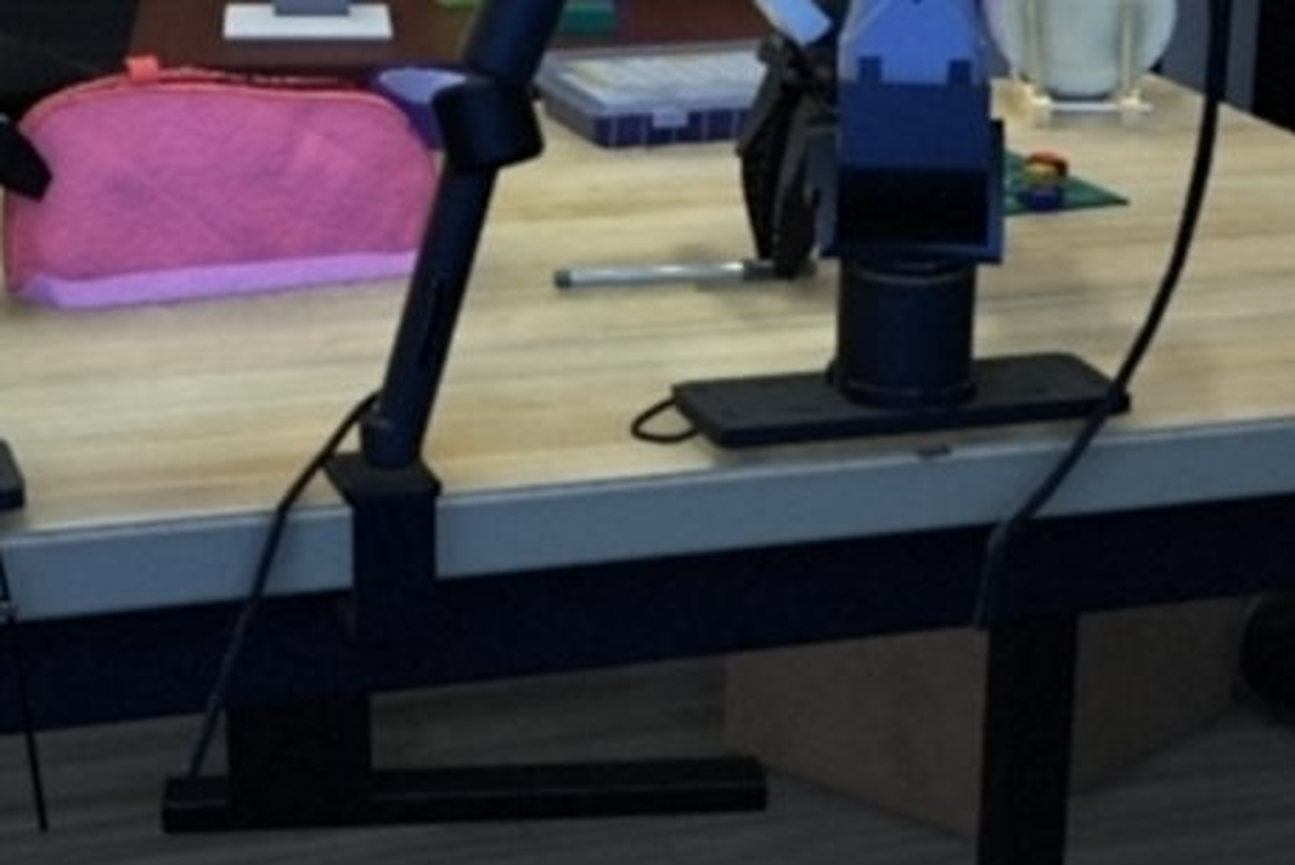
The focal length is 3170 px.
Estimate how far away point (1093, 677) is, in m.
3.224
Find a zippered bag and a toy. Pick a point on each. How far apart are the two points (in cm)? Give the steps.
Zippered bag: pixel (209, 204), depth ≈ 161.0 cm
Toy: pixel (1040, 187), depth ≈ 184.9 cm
Gap across the image ≈ 44.2 cm
Depth gap = 184.9 - 161.0 = 23.9 cm
Distance = √(gap across the image² + depth gap²) = √(44.2² + 23.9²) = 50.2 cm
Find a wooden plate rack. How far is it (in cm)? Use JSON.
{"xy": [1121, 108], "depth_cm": 206.1}
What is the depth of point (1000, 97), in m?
2.153
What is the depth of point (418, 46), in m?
2.857
